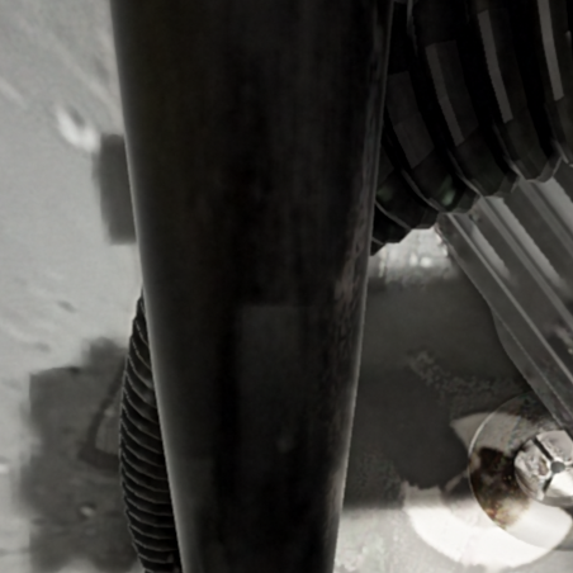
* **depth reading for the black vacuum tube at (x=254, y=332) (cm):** 6.1
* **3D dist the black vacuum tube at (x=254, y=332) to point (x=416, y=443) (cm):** 18.4
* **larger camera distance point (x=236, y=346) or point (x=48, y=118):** point (x=48, y=118)
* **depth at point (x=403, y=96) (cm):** 8.0
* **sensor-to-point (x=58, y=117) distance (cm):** 15.5
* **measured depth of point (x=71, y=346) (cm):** 17.8
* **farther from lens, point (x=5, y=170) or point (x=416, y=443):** point (x=416, y=443)
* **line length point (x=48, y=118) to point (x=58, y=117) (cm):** 0.3
